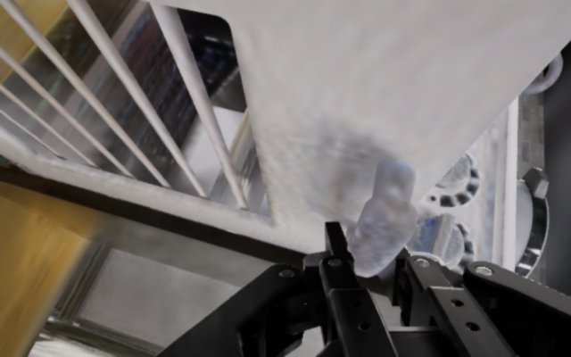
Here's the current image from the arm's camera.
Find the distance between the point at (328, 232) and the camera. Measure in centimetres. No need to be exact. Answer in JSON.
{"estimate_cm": 16}

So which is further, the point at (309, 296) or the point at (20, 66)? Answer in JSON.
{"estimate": "point at (20, 66)"}

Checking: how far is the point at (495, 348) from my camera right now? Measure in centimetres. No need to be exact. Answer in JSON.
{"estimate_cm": 8}

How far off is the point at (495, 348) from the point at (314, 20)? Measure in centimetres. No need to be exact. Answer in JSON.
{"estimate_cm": 9}

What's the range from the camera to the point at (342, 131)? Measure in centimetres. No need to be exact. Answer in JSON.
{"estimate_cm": 12}

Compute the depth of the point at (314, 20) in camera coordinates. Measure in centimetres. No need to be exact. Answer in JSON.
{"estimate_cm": 8}

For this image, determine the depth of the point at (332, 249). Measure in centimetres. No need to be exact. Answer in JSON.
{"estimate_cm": 14}

